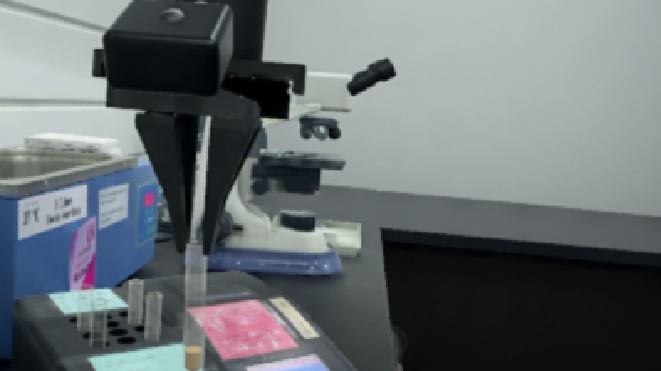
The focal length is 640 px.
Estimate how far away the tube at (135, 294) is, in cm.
52.6
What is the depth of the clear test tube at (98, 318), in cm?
46.1
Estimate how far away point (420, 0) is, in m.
2.112
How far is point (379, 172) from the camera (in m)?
2.198
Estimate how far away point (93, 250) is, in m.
0.811
